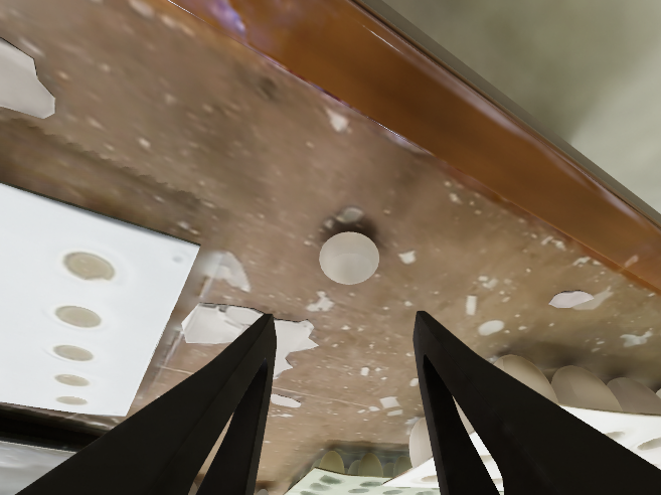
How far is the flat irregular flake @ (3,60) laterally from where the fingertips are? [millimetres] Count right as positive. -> -89
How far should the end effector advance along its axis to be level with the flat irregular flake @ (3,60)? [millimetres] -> 23
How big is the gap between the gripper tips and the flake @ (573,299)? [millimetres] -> 136
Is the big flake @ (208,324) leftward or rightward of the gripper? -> left
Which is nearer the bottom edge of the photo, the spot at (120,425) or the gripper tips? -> the spot at (120,425)
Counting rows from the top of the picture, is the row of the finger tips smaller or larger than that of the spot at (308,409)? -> smaller
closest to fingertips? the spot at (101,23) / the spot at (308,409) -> spot at (101,23)
